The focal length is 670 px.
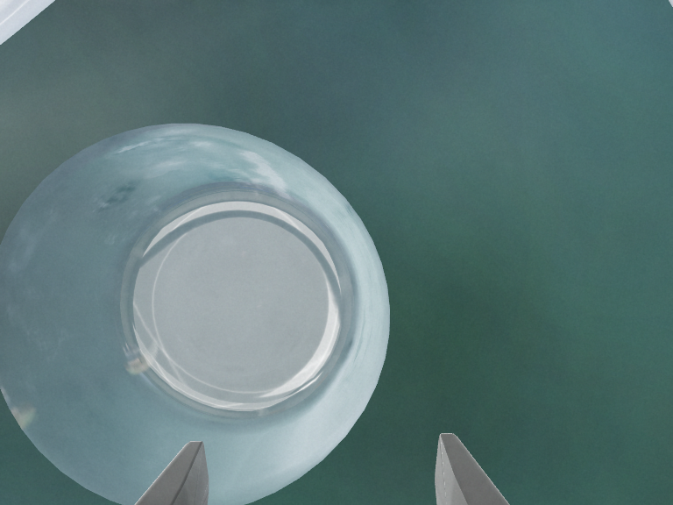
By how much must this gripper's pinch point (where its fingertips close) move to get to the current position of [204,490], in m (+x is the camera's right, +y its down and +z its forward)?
(-0.024, 0.006, -0.001)

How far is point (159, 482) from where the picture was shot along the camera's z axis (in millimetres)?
120

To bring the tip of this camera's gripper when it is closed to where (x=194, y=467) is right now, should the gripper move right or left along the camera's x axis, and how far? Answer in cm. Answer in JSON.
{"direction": "left", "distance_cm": 2.4}

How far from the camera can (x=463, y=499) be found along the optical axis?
11.2 centimetres

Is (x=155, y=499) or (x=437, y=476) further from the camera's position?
(x=437, y=476)

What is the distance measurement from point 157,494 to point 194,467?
0.014 metres

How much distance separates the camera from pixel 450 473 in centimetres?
12.2

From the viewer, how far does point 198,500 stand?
0.133m

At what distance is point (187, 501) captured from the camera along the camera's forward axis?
0.402ft

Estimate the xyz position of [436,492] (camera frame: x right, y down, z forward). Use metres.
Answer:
(0.021, 0.050, 0.139)

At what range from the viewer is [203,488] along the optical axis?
5.43 inches

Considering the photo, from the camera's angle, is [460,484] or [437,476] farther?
[437,476]

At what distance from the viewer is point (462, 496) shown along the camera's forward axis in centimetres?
11.3

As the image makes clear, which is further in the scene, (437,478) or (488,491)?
(437,478)

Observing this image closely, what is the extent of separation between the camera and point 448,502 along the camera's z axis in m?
0.125

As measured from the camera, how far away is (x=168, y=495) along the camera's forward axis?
0.115 metres

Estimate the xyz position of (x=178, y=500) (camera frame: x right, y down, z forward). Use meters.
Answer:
(-0.028, 0.043, 0.117)

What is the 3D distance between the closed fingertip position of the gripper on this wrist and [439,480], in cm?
2.5

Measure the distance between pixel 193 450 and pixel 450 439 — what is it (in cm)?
5.1

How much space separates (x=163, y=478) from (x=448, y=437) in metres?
0.055

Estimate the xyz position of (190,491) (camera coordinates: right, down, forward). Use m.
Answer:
(-0.027, 0.045, 0.125)
